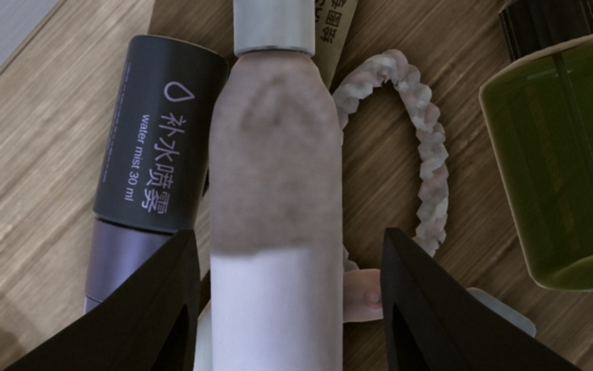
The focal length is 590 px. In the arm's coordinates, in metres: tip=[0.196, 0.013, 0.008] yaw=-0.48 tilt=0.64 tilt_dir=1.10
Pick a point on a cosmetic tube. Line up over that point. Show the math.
Cosmetic tube: pixel (282, 291)
Spot straight below the gripper: (291, 241)
Offset right in the image ≈ -0.002 m
Offset up in the image ≈ -0.013 m
Image right, in the arm's axes = (cos(yaw), sin(yaw)) = (cos(-0.48), sin(-0.48)) = (0.887, -0.462)
Image up, in the arm's axes = (-sin(yaw), cos(yaw)) = (0.462, 0.887)
Move = offset right × image right + offset up × image up = -0.002 × (0.887, -0.462) + (-0.013) × (0.462, 0.887) = (-0.008, -0.011) m
Target = tip + move = (0.196, 0.013) + (-0.008, -0.011) = (0.188, 0.002) m
Distance to move = √((-0.008)² + (-0.011)²) = 0.014 m
Lined up before the move (within 0.02 m)? 0.014 < 0.02, so yes
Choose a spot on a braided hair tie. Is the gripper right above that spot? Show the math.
Braided hair tie: pixel (413, 100)
Spot straight below the gripper: (291, 241)
Offset right in the image ≈ 0.035 m
Offset up in the image ≈ 0.037 m
Image right, in the arm's axes = (cos(yaw), sin(yaw)) = (cos(-0.48), sin(-0.48)) = (0.887, -0.462)
Image up, in the arm's axes = (-sin(yaw), cos(yaw)) = (0.462, 0.887)
Move = offset right × image right + offset up × image up = 0.035 × (0.887, -0.462) + 0.037 × (0.462, 0.887) = (0.048, 0.017) m
Target = tip + move = (0.196, 0.013) + (0.048, 0.017) = (0.244, 0.030) m
Distance to move = √(0.048² + 0.017²) = 0.051 m
Lined up (within 0.02 m)? 0.051 ≥ 0.02, so no
